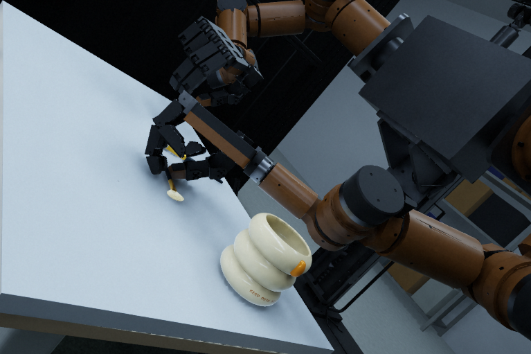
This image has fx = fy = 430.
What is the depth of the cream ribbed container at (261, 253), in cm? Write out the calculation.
Real span ≈ 10.2 cm
Edges: (238, 233), (291, 286)
Apparent span = sqrt((291 - 238)^2 + (286 - 233)^2) = 75 px
Depth = focal length * real span / apparent span = 430 * 10.2 / 75 = 58.5 cm
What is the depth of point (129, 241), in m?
0.52
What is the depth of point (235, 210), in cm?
86.2
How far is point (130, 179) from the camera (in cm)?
66.0
